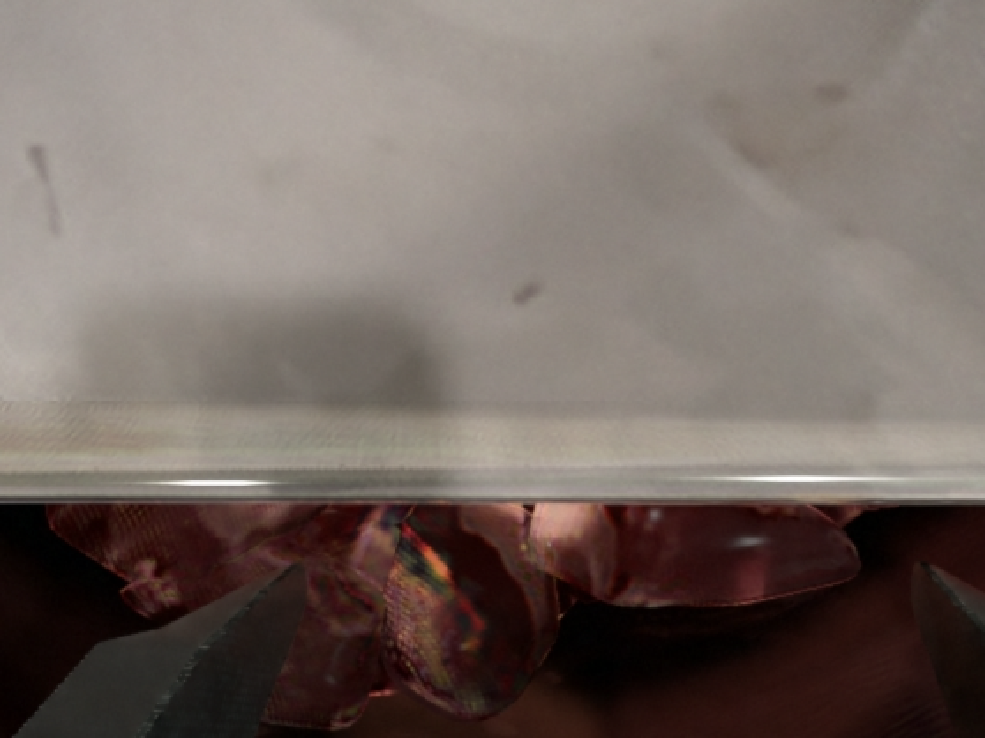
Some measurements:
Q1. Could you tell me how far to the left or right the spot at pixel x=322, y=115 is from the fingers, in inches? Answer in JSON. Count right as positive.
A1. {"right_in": -1.6}

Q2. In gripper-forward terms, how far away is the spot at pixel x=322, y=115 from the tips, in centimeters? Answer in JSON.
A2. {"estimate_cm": 0.9}

